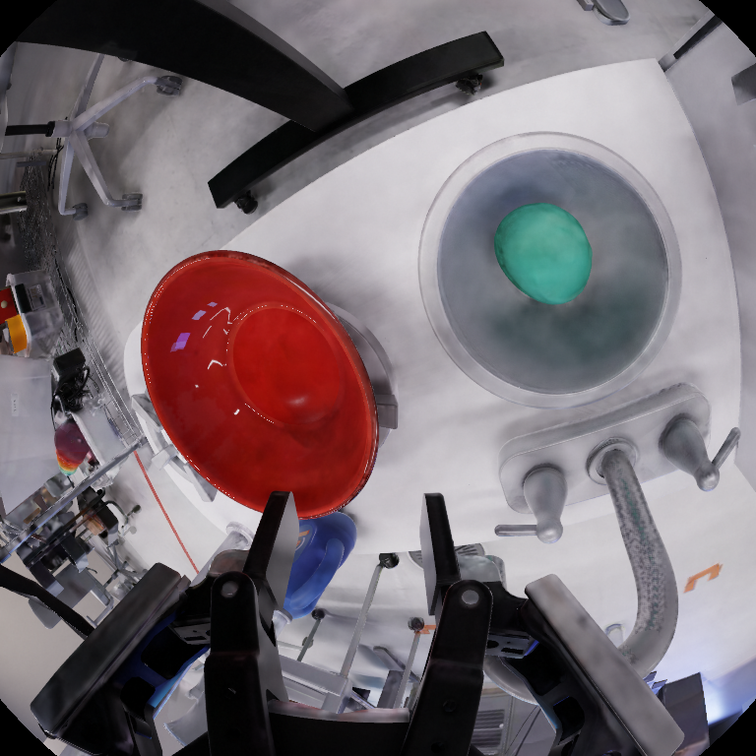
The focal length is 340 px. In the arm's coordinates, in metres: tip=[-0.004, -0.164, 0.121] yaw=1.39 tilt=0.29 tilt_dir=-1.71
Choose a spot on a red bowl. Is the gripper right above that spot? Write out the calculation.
Red bowl: at (230, 415)
Where the gripper would land: (418, 381)
Error right in the picture ≈ -0.125 m
Error up in the picture ≈ -0.026 m
Picture right, in the arm's axes = (cos(yaw), sin(yaw)) = (cos(1.39), sin(1.39)) = (0.180, 0.984)
Picture up, in the arm's axes = (-sin(yaw), cos(yaw)) = (-0.984, 0.180)
Move = error right × picture right + error up × picture up = -0.125 × (0.180, 0.984) + (-0.026) × (-0.984, 0.180) = (0.003, -0.128) m
Goal = tip + move = (-0.004, -0.164) + (0.003, -0.128) = (-0.001, -0.292) m
Distance to move = √(0.003² + (-0.128)²) = 0.128 m
Lined up (within 0.02 m)? 0.128 ≥ 0.02, so no
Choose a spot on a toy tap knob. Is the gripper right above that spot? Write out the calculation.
Toy tap knob: at (551, 500)
Where the gripper would land: (418, 381)
Error right in the picture ≈ 0.091 m
Error up in the picture ≈ -0.044 m
Picture right, in the arm's axes = (cos(yaw), sin(yaw)) = (cos(1.39), sin(1.39)) = (0.180, 0.984)
Picture up, in the arm's axes = (-sin(yaw), cos(yaw)) = (-0.984, 0.180)
Move = error right × picture right + error up × picture up = 0.091 × (0.180, 0.984) + (-0.044) × (-0.984, 0.180) = (0.060, 0.082) m
Goal = tip + move = (-0.004, -0.164) + (0.060, 0.082) = (0.056, -0.082) m
Distance to move = √(0.060² + 0.082²) = 0.102 m
Lined up (within 0.02 m)? 0.102 ≥ 0.02, so no
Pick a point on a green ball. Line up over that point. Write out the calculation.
Green ball: at (535, 256)
Where the gripper would land: (418, 381)
Error right in the picture ≈ 0.064 m
Error up in the picture ≈ 0.083 m
Picture right, in the arm's axes = (cos(yaw), sin(yaw)) = (cos(1.39), sin(1.39)) = (0.180, 0.984)
Picture up, in the arm's axes = (-sin(yaw), cos(yaw)) = (-0.984, 0.180)
Move = error right × picture right + error up × picture up = 0.064 × (0.180, 0.984) + 0.083 × (-0.984, 0.180) = (-0.070, 0.078) m
Goal = tip + move = (-0.004, -0.164) + (-0.070, 0.078) = (-0.074, -0.086) m
Distance to move = √((-0.070)² + 0.078²) = 0.105 m
Lined up already (within 0.02 m)? 0.105 ≥ 0.02, so no
